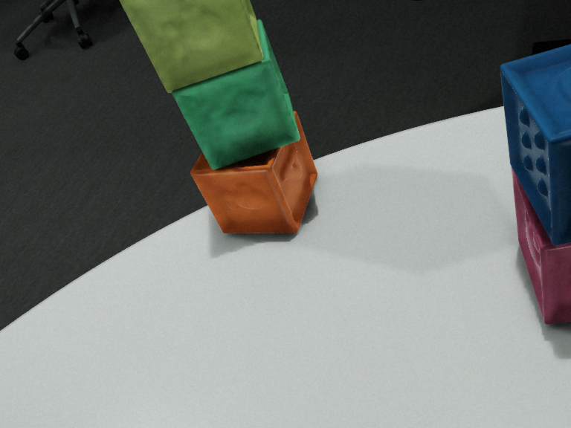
- lens-to-green block seen at (237,114) distance (cm): 32
- nearer item, the spot at (122,380) vs the spot at (402,113): spot at (122,380)
- the spot at (504,255) camera range (cm): 30
- lens-to-spot at (265,311) distance (cm): 32
- range to the spot at (172,234) (cm): 40
- the spot at (415,331) camera distance (cm): 28
